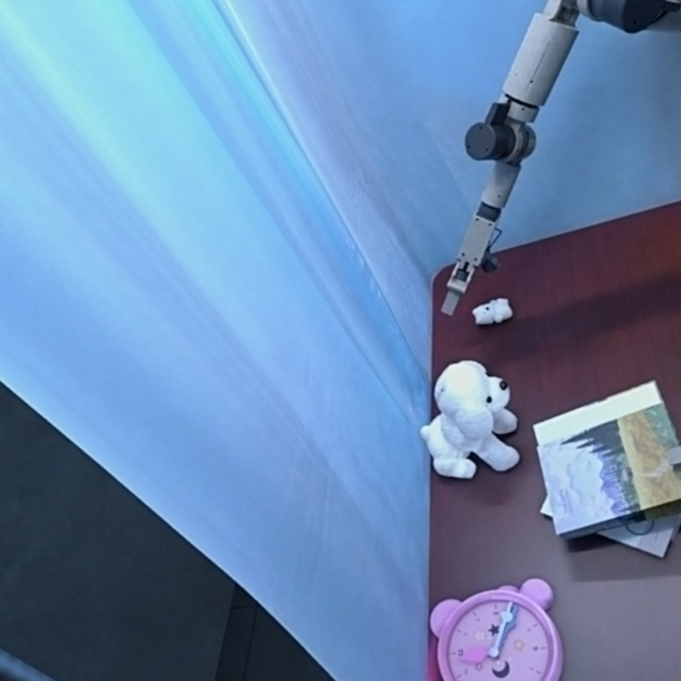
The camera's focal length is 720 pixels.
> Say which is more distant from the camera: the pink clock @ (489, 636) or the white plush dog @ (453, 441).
the white plush dog
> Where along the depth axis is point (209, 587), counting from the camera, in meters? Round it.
about 2.1m
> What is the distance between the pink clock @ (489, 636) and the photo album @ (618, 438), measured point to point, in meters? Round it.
about 0.3m
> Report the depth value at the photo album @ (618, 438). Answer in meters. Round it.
about 1.0m
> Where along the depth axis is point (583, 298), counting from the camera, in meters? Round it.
about 1.4m
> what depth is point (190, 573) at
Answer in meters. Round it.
about 2.0m
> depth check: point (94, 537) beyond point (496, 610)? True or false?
true
